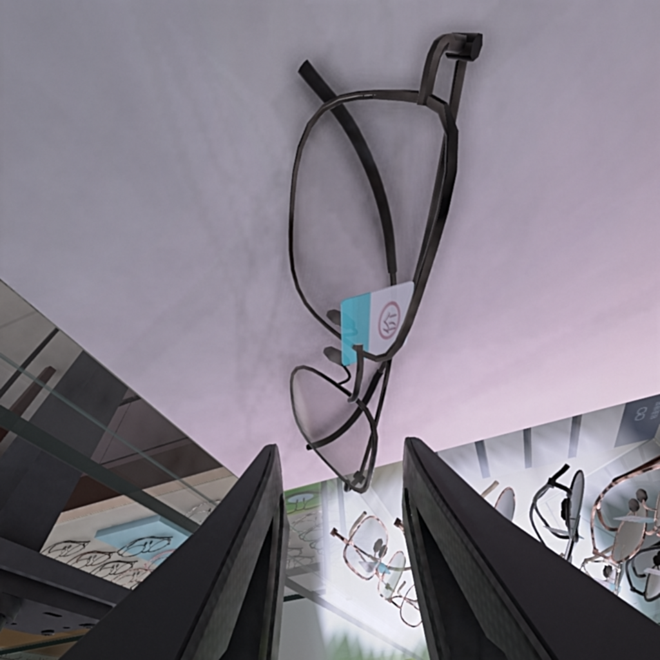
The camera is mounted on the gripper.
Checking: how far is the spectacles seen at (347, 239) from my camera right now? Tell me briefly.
I'd estimate 6.6 centimetres.

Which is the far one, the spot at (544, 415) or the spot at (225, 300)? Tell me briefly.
the spot at (544, 415)

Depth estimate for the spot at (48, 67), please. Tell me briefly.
I'd estimate 6.1 centimetres.

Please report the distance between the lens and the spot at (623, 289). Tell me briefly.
10.0 centimetres or so.

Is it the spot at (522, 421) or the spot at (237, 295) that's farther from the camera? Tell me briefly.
the spot at (522, 421)

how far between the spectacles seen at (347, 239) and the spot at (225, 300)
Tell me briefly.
About 4.4 centimetres.

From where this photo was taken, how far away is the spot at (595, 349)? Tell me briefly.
11.5 centimetres from the camera.

